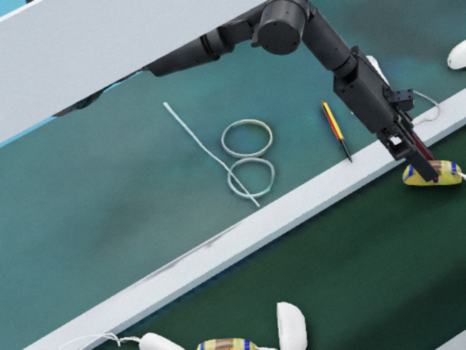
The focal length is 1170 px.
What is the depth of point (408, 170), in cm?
181.1
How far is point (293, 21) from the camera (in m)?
1.570
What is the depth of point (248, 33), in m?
1.640
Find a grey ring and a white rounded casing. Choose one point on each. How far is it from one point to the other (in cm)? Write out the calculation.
Grey ring: pixel (260, 123), depth ≈ 192.8 cm
White rounded casing: pixel (287, 324), depth ≈ 167.0 cm
Difference across the image ≈ 29.9 cm
Depth difference = 192.8 - 167.0 = 25.8 cm
Distance = sqrt(difference across the image^2 + depth difference^2) = sqrt(29.9^2 + 25.8^2) = 39.5 cm
